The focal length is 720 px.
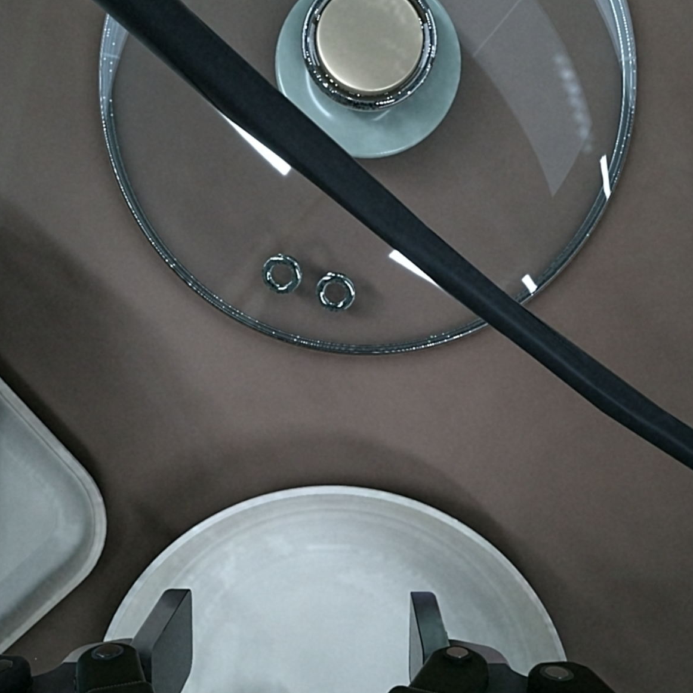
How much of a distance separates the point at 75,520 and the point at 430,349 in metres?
0.17

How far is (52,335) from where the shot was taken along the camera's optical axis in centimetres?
31.6

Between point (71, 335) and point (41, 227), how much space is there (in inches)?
1.90

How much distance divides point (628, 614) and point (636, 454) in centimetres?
7.2

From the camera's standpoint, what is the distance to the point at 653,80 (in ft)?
1.01

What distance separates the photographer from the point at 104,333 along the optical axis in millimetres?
316

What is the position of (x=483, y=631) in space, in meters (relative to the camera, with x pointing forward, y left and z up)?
(0.314, -0.059, -0.124)

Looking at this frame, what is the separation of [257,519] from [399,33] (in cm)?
19.7

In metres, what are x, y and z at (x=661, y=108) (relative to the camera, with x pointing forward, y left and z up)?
(0.309, -0.135, 0.101)

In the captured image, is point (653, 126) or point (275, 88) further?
point (653, 126)

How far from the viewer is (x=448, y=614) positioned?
0.32 m

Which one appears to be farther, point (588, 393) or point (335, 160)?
point (588, 393)

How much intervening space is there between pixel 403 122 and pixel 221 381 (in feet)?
0.44

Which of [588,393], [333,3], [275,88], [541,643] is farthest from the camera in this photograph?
[541,643]

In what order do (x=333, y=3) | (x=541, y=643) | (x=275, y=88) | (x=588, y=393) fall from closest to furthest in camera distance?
1. (x=275, y=88)
2. (x=588, y=393)
3. (x=333, y=3)
4. (x=541, y=643)

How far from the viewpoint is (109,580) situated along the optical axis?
1.057ft

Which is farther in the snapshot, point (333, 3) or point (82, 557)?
point (82, 557)

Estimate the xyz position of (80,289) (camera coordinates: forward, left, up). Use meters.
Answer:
(0.315, 0.116, 0.025)

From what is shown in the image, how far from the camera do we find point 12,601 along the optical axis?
0.32 m

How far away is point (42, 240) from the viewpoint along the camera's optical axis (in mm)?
314

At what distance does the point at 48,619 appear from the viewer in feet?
1.06

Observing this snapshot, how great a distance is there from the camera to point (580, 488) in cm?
31.8

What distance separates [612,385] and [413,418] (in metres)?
0.23
